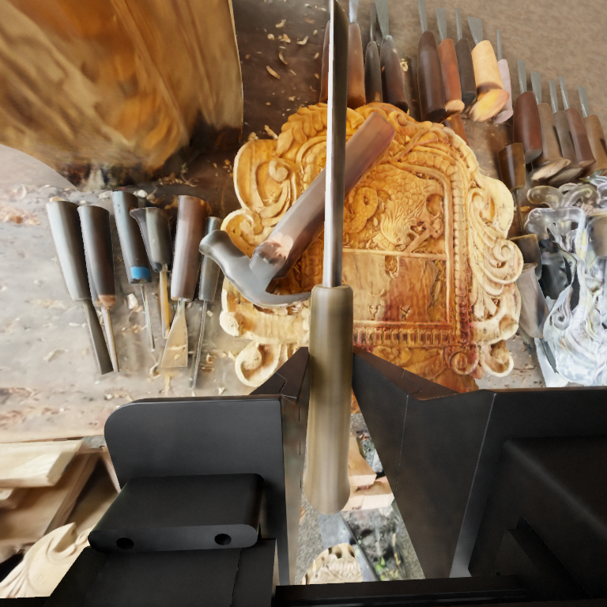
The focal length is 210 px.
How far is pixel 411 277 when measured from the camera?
25.2cm

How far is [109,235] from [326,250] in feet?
1.034

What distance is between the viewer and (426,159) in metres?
0.266

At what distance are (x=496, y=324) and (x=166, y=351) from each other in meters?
0.424

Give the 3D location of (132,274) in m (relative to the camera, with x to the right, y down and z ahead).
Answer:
(-0.208, -0.035, 0.254)

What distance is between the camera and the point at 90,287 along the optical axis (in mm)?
249

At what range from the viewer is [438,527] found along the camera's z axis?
0.155 ft

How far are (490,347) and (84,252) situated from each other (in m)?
0.520

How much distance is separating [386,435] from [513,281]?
332 mm

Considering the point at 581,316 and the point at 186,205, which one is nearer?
the point at 186,205

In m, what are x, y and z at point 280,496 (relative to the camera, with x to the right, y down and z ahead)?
(-0.004, 0.035, 0.038)

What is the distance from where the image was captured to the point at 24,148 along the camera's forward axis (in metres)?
0.202

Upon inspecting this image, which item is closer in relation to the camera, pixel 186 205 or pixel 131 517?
pixel 131 517

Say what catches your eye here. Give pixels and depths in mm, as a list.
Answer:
- brown handled hammer (284,239): 208 mm
- olive-brown handled chisel (329,390): 90 mm
- crumpled silvery sheets (582,361): 321 mm

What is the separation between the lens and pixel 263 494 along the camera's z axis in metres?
0.036

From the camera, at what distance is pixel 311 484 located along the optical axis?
109 mm

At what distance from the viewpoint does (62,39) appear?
138 mm

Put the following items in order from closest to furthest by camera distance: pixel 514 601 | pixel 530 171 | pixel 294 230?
pixel 514 601 < pixel 294 230 < pixel 530 171
